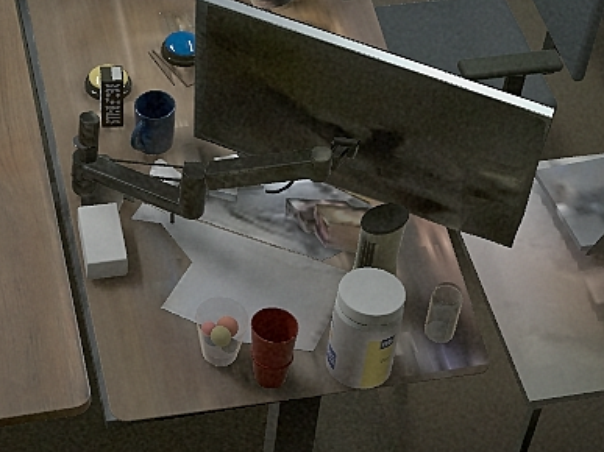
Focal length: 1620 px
Prompt: For this image, is the point at <102, 39> less than 20 feet away from the camera? Format: JSON
Response: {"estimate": true}

Prompt: Find the real distance, not the image one, between the clear cup @ <220, 309> and the white cylindrical container @ <347, 357>. Use feet. Format: JSON
Response: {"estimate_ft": 0.8}

Prompt: The red cup @ <275, 348> — depth? Use feet. Format: JSON
Response: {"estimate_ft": 8.9}

Prompt: The computer monitor @ <241, 105> — depth? Use feet. Format: JSON
Response: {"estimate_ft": 9.4}

Prompt: the depth at the point at <370, 273>? Use feet. Format: JSON
Response: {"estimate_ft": 8.9}

Prompt: Compute the depth of the clear cup @ <220, 309> in camera coordinates. Use feet. Format: JSON
Response: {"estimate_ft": 9.2}

